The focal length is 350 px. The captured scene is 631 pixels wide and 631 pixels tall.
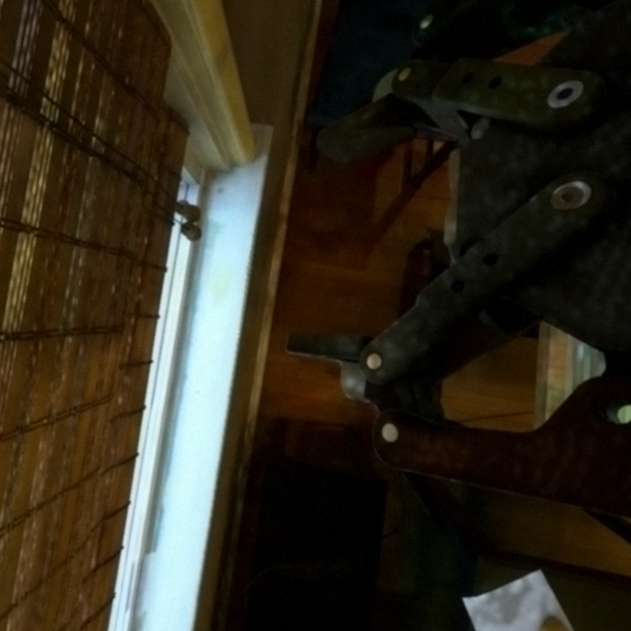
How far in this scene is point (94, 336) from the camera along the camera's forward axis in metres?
0.195

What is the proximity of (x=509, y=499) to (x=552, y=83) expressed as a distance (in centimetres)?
180.3

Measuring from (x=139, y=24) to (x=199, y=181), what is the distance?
0.982ft

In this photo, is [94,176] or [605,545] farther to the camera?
[605,545]

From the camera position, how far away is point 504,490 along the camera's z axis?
8.4 cm

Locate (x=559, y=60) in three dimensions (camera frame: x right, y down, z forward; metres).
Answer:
(0.057, -0.064, 0.097)

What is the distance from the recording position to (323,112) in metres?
1.029

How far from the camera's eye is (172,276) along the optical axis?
48.0 centimetres

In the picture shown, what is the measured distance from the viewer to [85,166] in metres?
0.164

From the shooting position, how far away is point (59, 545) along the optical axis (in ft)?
0.655

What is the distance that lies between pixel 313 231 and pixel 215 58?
48.24 inches

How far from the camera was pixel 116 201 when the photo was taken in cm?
19.3

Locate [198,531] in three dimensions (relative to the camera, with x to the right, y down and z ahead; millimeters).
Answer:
(-187, 314, 515)

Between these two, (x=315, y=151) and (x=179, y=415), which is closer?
(x=179, y=415)

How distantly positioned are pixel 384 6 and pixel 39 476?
1361 mm

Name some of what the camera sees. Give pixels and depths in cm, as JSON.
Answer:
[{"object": "cord", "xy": [192, 232], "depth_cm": 32.7}]

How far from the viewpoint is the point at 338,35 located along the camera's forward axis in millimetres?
1025

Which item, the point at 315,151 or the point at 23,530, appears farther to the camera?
the point at 315,151
